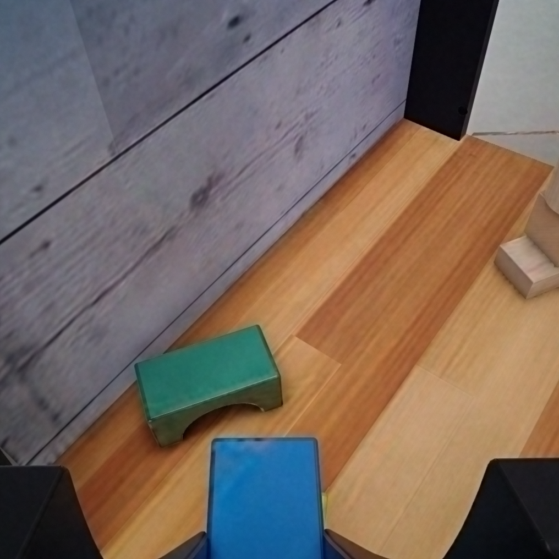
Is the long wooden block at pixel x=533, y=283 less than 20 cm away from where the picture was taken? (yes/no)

no

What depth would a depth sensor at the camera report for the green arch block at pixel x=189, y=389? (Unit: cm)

26 cm

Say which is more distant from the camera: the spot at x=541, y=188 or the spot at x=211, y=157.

the spot at x=541, y=188

